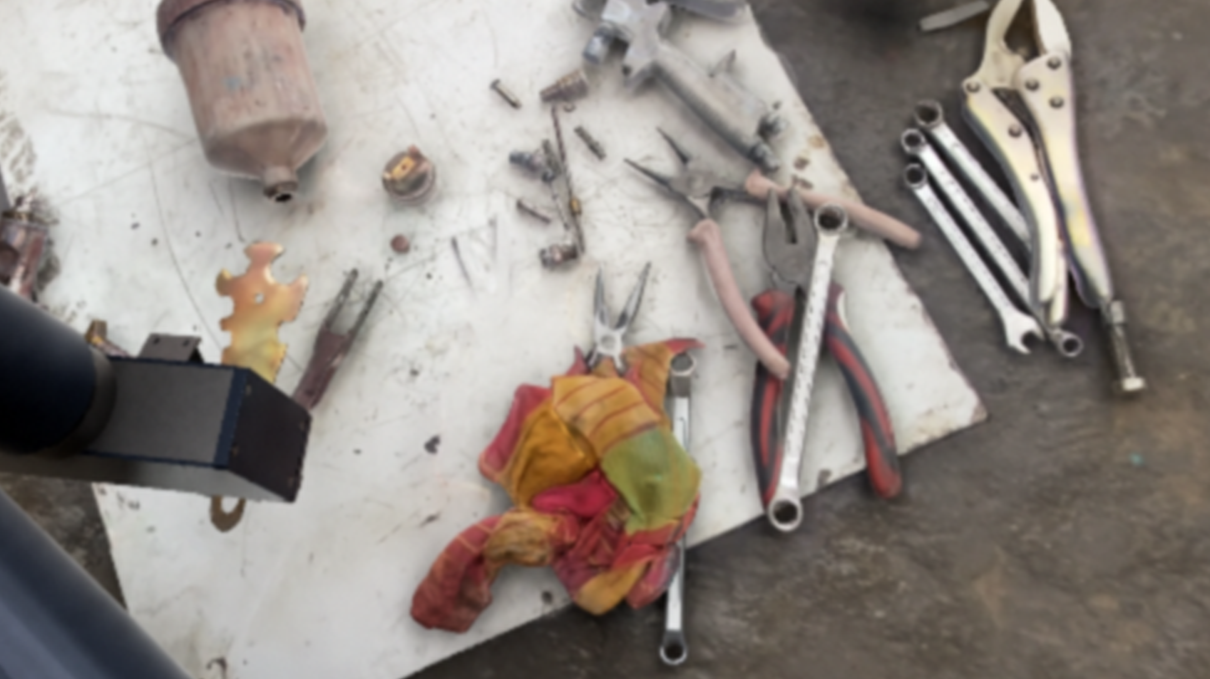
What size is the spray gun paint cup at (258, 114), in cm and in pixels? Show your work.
Actual span: about 13.2 cm
Endpoints: (222, 0), (286, 201)
Span in pixels = sqrt((286 - 222)^2 + (201 - 0)^2) = 211 px
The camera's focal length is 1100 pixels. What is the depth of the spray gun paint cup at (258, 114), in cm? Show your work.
Depth = focal length * actual span / span in pixels = 1100 * 13.2 / 211 = 68.8 cm
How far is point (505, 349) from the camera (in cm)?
69.9
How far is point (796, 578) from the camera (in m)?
0.63
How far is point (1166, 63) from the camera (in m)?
0.67
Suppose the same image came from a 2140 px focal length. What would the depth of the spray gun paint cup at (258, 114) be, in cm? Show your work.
Depth = focal length * actual span / span in pixels = 2140 * 13.2 / 211 = 133.9 cm
